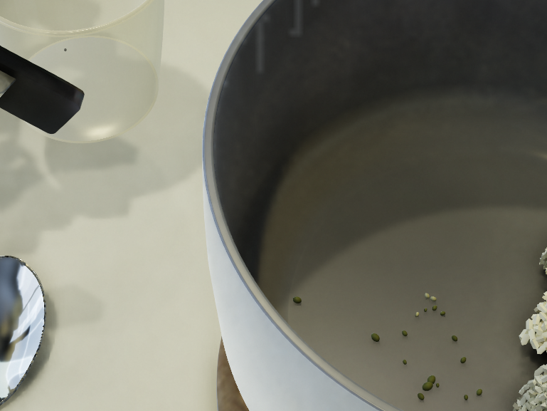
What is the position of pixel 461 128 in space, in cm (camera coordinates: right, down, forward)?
(7.5, -3.1, 46.4)

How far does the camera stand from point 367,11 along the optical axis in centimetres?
41.1

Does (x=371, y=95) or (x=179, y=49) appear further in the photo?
(x=179, y=49)

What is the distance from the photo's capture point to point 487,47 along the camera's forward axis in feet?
1.45

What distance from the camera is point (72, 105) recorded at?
15.45 inches

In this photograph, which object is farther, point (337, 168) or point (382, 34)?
point (337, 168)

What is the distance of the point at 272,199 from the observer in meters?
0.44

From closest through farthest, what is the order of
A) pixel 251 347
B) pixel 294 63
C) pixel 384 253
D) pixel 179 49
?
pixel 251 347 < pixel 294 63 < pixel 384 253 < pixel 179 49

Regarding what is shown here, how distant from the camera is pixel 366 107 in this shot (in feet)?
1.49

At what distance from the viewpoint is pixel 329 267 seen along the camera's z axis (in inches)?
17.04

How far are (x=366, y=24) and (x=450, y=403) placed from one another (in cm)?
13.7

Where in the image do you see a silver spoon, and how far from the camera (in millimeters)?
[10, 312], 429 millimeters

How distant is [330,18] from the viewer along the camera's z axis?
1.320 ft

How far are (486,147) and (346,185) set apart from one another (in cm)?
5.9

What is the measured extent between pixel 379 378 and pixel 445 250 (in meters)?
0.06

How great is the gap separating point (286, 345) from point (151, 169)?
0.634 feet

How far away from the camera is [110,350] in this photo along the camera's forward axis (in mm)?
431

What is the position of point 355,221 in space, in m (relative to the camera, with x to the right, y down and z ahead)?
(0.031, 0.006, 0.445)
